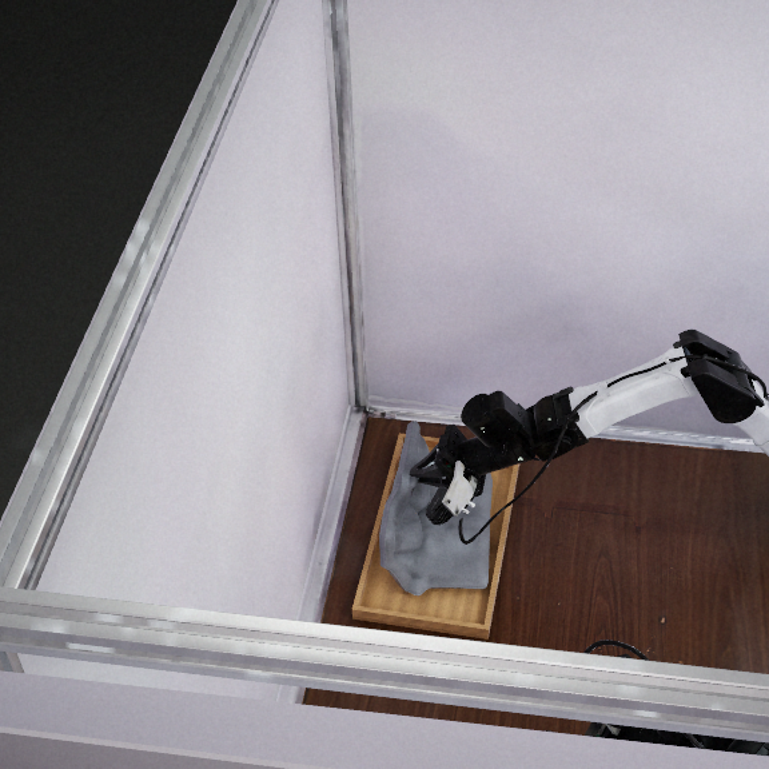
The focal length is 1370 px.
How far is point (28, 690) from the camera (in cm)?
87.4
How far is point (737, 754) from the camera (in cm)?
81.8
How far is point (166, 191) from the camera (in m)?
1.22
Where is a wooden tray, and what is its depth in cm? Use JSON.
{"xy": [407, 618], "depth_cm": 206.6}
